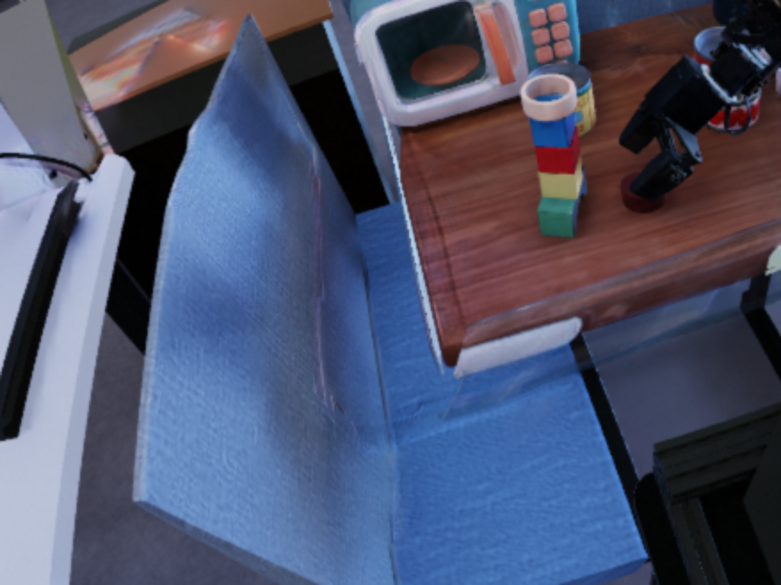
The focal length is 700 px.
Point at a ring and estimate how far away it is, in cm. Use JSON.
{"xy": [570, 91], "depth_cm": 50.9}
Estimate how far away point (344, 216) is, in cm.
99.2
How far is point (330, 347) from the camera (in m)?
0.740
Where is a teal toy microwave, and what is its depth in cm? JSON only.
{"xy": [515, 8], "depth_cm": 66.5}
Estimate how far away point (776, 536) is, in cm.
35.0
